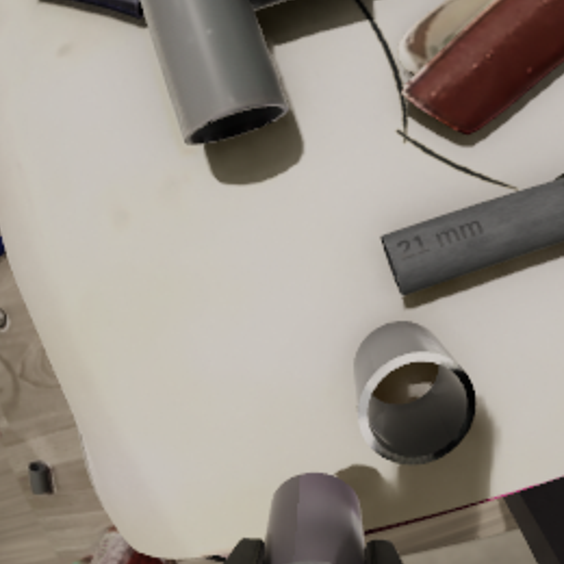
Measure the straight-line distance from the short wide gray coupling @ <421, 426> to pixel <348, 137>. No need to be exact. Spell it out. ten centimetres
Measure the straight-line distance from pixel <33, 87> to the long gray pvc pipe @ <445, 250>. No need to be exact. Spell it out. seventeen centimetres
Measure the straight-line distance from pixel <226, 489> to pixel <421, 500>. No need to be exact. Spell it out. eight centimetres
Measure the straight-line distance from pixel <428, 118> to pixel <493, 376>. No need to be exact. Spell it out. ten centimetres
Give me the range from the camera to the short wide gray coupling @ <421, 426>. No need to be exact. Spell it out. fifteen centimetres
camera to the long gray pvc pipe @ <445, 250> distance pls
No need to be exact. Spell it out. fourteen centimetres
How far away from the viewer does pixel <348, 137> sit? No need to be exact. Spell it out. sixteen centimetres
